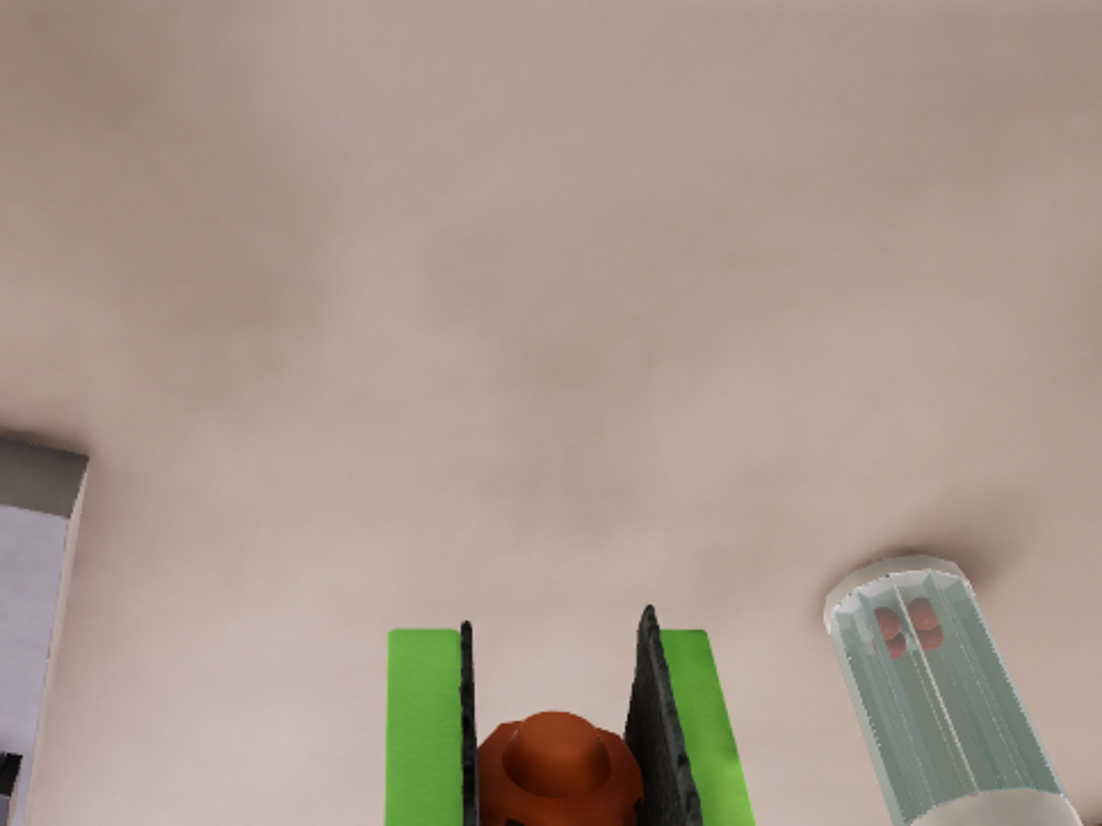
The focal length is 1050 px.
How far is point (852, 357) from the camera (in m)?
0.158
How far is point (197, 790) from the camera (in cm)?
24.8
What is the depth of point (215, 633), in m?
0.204
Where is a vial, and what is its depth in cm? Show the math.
Location: (895, 651)
Edges: (871, 757), (1026, 706)
Size in pixels = sqrt((1026 - 871)^2 + (757 - 706)^2) = 163 px
Actual size: about 2.6 cm
Distance = focal length * actual size / size in pixels = 1050 * 2.6 / 163 = 16.7 cm
